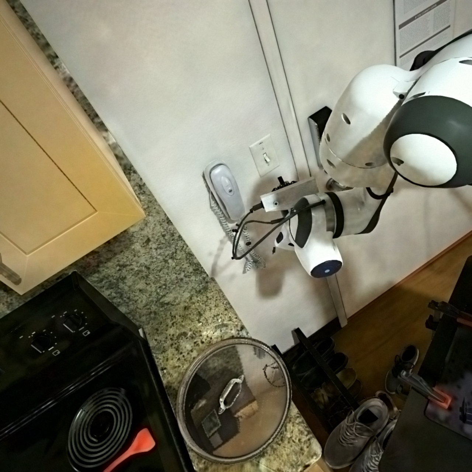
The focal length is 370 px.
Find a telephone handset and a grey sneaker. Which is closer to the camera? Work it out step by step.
Telephone handset: at (222, 185), depth: about 97.3 cm
Grey sneaker: at (344, 436), depth: about 125.9 cm
Compare the depths: 97.3 < 125.9
Answer: telephone handset
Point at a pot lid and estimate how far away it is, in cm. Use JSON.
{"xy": [215, 405], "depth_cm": 95.6}
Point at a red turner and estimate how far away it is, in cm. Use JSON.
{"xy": [146, 443], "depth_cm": 90.0}
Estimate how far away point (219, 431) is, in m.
0.918
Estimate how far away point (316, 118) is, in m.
1.069
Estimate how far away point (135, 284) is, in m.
1.104
